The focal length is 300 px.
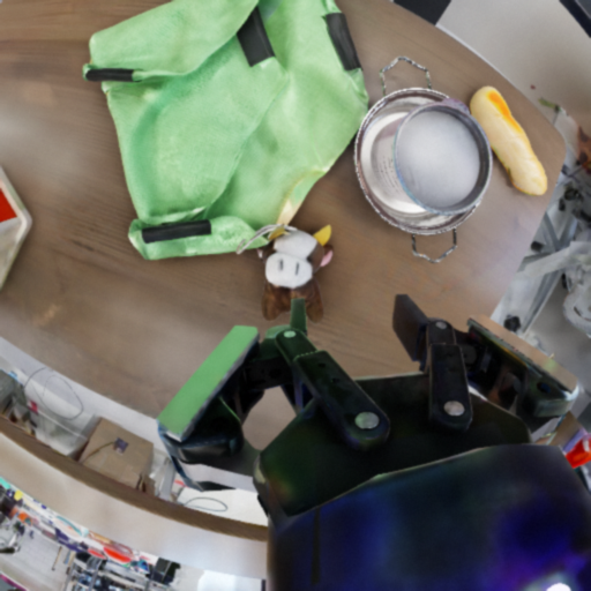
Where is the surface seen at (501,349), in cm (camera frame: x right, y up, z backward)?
(8.3, -2.2, -9.9)

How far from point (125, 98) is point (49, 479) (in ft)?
0.989

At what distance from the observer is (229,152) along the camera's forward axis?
0.183 meters

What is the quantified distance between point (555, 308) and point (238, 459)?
5.207ft

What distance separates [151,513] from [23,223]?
0.267 metres

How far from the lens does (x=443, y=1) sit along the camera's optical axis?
48.0cm

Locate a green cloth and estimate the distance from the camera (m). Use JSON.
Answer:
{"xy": [203, 182], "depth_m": 0.193}

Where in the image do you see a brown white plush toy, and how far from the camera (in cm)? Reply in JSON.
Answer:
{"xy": [293, 247], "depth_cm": 19.0}

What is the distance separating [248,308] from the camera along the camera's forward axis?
0.775 feet

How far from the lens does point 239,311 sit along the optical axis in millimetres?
237

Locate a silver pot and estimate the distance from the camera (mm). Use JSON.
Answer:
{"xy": [376, 118], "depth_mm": 180}

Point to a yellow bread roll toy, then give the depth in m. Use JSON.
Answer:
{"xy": [515, 149], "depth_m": 0.165}

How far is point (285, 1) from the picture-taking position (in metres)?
0.135

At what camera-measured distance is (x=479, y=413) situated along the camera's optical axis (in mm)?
74

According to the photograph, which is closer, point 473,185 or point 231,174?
point 473,185

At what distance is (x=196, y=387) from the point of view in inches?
3.32

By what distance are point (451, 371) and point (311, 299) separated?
0.407 ft

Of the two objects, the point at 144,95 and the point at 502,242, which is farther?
the point at 502,242

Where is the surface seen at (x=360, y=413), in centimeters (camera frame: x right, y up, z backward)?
(1.7, -3.1, -7.2)

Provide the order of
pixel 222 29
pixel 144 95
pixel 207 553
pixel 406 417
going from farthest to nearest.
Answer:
1. pixel 207 553
2. pixel 144 95
3. pixel 222 29
4. pixel 406 417

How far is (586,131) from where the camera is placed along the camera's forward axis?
719 millimetres
